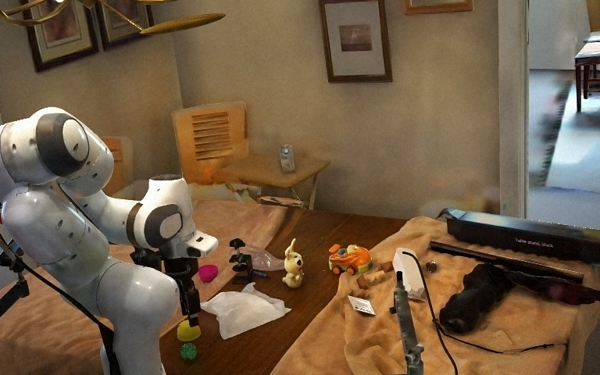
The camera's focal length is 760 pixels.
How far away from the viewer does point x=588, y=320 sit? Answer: 201 cm
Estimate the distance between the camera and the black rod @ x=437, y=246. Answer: 220 cm
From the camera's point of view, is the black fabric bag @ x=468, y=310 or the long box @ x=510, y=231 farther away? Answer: The long box
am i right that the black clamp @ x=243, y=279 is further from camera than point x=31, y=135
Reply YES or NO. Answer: YES
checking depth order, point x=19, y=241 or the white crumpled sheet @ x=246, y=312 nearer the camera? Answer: Point x=19, y=241
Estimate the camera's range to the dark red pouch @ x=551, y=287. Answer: 187 cm
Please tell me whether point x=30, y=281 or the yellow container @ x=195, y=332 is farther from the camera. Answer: Point x=30, y=281
